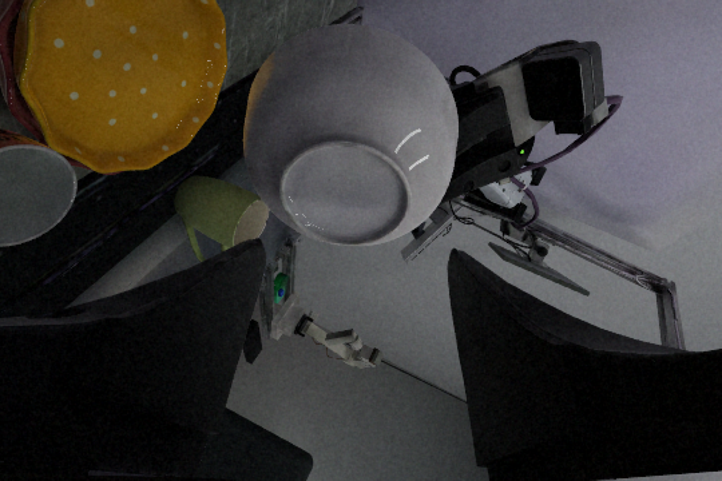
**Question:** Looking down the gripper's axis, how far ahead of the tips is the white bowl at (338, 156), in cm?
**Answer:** 3.4 cm.

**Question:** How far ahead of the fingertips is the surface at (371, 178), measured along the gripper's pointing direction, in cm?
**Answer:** 3.3 cm.

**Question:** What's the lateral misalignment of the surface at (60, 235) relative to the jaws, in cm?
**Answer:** Left by 31.1 cm.

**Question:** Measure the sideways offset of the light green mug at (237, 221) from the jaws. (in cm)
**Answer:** Left by 18.0 cm.

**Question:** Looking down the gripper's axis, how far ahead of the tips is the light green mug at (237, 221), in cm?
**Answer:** 20.7 cm.

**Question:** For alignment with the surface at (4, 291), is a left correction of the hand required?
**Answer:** Yes.

